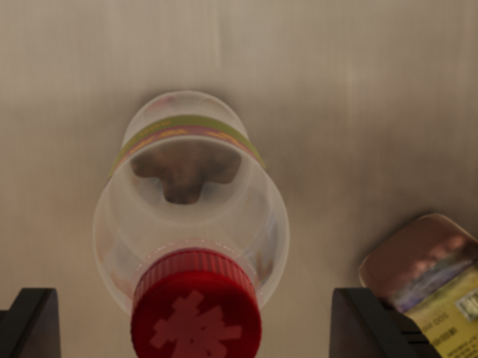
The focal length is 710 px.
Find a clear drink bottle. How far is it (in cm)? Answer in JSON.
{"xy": [157, 209], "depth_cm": 18.8}
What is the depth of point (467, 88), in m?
0.37
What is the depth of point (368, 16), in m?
0.36
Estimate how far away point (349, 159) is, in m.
0.38
